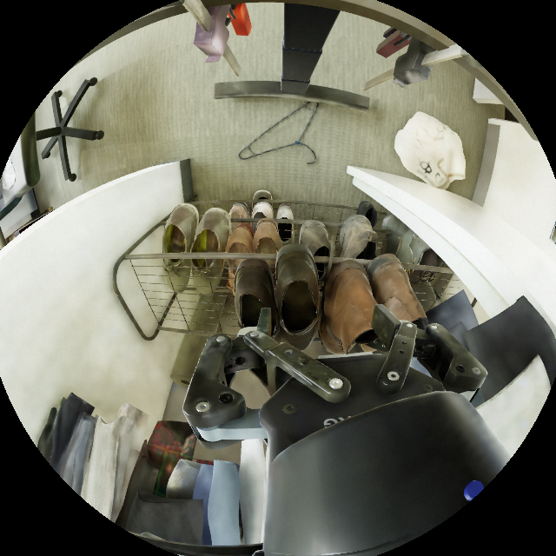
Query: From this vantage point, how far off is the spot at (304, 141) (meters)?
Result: About 0.684m
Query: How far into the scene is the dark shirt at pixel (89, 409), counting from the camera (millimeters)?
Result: About 196mm
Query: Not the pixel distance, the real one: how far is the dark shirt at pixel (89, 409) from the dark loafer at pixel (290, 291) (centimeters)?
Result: About 48.3cm
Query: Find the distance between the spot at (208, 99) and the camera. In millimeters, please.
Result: About 562mm
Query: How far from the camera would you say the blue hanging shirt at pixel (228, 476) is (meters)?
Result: About 0.107m
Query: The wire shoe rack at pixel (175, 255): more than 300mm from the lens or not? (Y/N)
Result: Y
